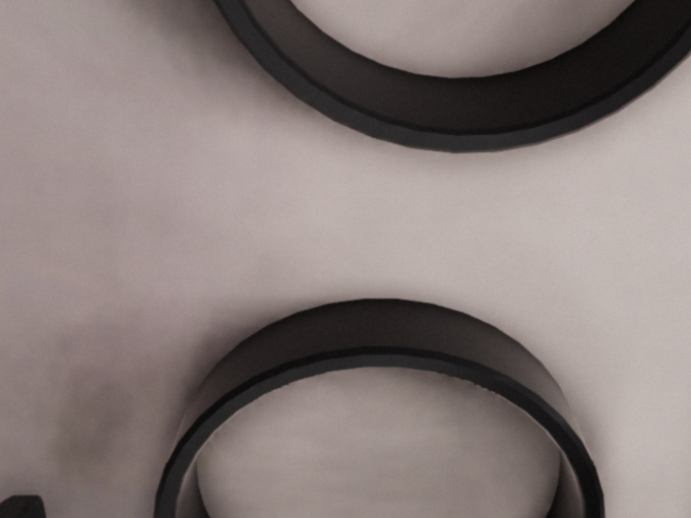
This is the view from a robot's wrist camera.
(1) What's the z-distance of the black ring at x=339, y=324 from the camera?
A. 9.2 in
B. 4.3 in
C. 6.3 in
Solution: B
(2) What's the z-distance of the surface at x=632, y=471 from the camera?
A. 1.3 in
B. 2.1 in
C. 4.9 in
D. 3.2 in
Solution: C
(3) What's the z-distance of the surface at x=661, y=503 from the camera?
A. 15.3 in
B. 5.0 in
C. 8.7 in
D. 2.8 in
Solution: B
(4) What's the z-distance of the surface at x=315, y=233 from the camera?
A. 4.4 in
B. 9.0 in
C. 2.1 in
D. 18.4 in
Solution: A
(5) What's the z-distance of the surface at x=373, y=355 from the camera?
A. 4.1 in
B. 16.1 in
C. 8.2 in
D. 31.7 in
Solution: A
